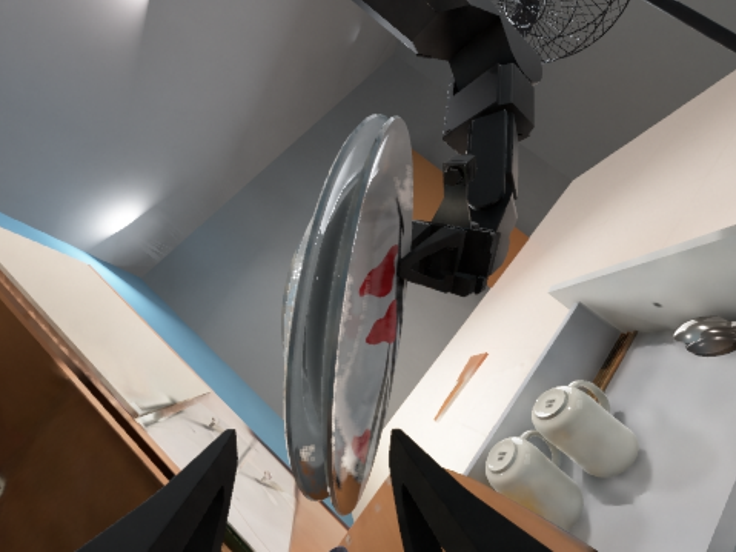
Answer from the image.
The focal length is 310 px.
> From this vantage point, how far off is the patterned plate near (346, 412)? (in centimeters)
20.8 cm
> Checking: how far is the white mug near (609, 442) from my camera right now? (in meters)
0.443 m
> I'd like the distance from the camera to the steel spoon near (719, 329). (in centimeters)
47.1 cm
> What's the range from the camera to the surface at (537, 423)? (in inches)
18.9 in
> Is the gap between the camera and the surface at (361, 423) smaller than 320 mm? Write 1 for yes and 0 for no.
1
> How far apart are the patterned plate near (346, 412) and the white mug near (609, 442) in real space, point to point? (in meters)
0.411 m
